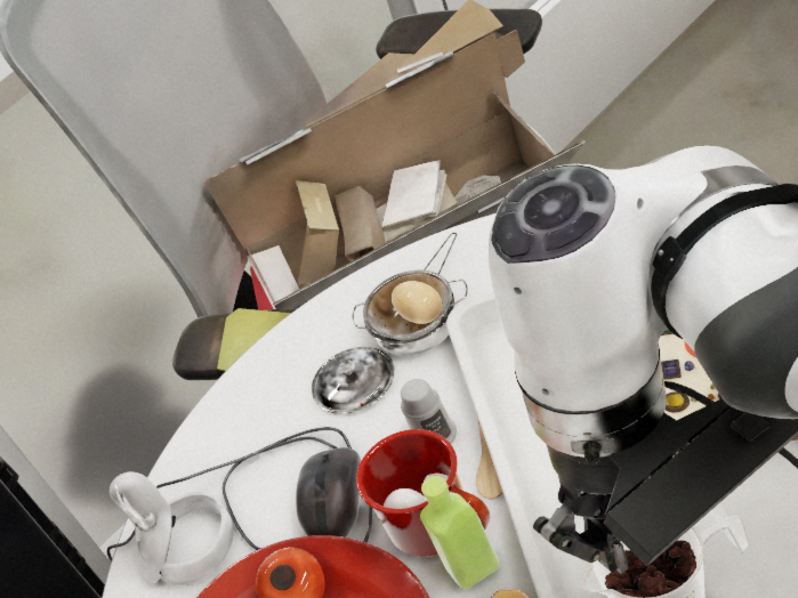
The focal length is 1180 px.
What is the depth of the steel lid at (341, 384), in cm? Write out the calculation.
True size ≈ 9.2 cm
Endpoints: (314, 399), (391, 360)
Size in pixels = √((391 - 314)² + (399 - 360)²) = 86 px
Distance from the camera = focal length · true size / size in pixels = 1180 · 9.2 / 86 = 126.2 cm
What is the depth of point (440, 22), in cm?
173.7
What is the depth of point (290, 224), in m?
1.702
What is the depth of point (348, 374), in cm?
123.6
